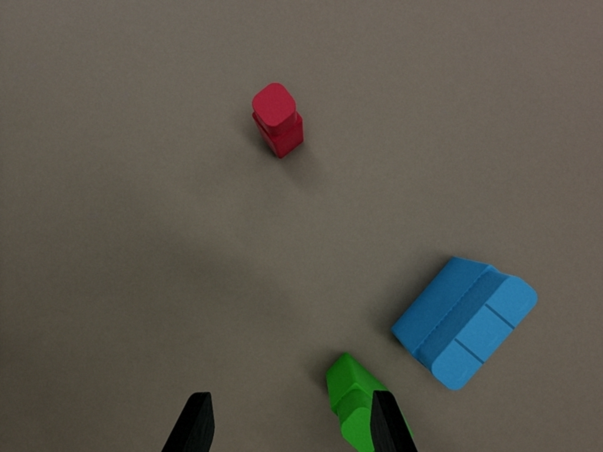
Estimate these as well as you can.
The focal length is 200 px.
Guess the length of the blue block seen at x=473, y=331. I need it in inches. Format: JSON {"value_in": 3.4}
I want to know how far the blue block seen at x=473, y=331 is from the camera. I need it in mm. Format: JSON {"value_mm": 140}
